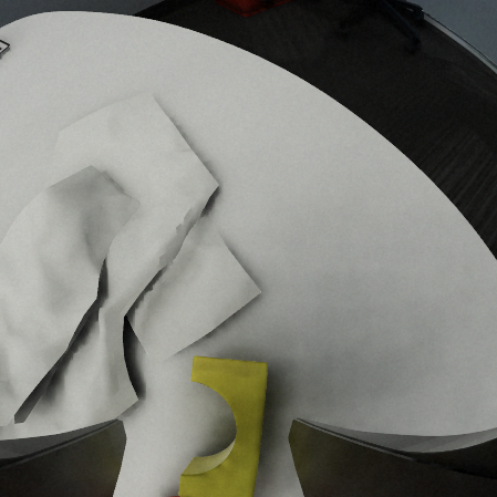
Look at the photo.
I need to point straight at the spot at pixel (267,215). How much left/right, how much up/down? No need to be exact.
right: 3 cm, up: 5 cm
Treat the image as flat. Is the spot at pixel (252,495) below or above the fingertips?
below
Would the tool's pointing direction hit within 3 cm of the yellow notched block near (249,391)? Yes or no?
yes
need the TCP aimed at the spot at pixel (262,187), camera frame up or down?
up
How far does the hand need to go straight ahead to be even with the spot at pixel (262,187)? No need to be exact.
11 cm
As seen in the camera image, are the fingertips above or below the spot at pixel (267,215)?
below
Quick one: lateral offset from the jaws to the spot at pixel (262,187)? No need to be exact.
right: 3 cm
